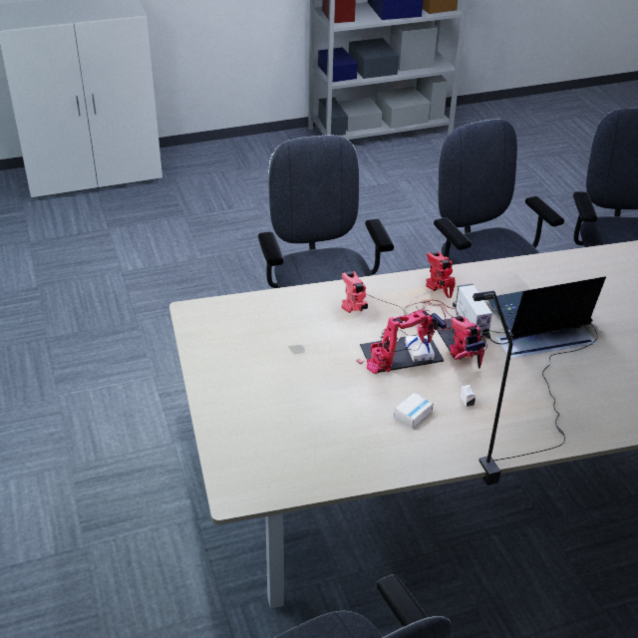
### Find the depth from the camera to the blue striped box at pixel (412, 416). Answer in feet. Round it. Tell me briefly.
12 feet, roughly.

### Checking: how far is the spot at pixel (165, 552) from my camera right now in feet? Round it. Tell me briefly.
It's about 14 feet away.

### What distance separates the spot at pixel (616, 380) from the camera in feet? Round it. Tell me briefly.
I'd estimate 13 feet.

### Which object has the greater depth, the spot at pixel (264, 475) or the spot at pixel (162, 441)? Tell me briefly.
I'd go with the spot at pixel (162, 441).

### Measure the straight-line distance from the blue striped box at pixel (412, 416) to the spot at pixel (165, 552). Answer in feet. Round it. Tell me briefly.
My estimate is 4 feet.

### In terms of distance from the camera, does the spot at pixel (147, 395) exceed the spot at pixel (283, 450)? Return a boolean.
True

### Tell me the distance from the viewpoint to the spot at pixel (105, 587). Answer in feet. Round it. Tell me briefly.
Approximately 13 feet.

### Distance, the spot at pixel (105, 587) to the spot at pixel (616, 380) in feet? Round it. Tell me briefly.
Around 8 feet, point to point.

